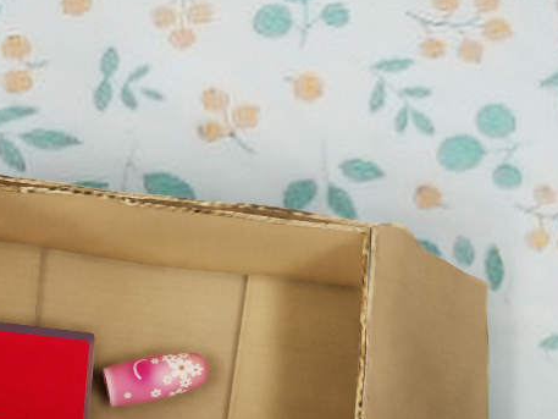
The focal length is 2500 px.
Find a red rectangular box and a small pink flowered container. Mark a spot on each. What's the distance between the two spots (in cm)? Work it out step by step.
Red rectangular box: at (39, 403), depth: about 185.7 cm
Small pink flowered container: at (139, 373), depth: about 184.6 cm
Difference across the image: about 7.8 cm
Depth difference = 185.7 - 184.6 = 1.1 cm
Total distance = sqrt(difference across the image^2 + depth difference^2) = sqrt(7.8^2 + 1.1^2) = 7.9 cm
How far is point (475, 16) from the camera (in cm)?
198.4
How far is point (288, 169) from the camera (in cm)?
194.2
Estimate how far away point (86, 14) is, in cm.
200.6
